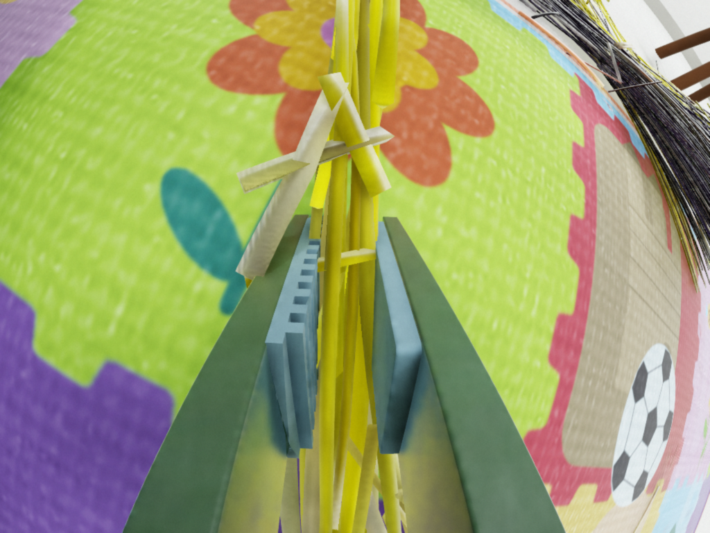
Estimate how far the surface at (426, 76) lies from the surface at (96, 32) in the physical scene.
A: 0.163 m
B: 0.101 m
A
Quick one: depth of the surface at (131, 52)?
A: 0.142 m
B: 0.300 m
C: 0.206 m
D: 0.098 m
D
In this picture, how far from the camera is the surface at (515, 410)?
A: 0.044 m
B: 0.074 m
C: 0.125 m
C
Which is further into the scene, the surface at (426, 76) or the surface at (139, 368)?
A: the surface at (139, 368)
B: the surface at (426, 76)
B
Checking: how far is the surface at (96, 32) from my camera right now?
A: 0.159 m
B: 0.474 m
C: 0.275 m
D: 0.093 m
D
